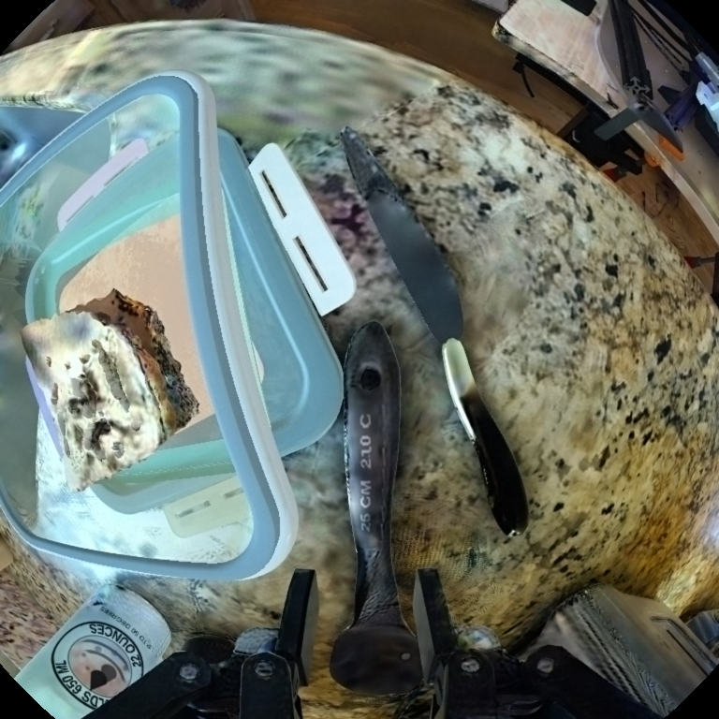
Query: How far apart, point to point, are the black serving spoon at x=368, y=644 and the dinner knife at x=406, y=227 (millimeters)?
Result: Approximately 248 millimeters.
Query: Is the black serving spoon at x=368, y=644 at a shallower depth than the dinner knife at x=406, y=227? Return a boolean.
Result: False
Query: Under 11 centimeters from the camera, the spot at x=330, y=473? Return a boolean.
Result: False
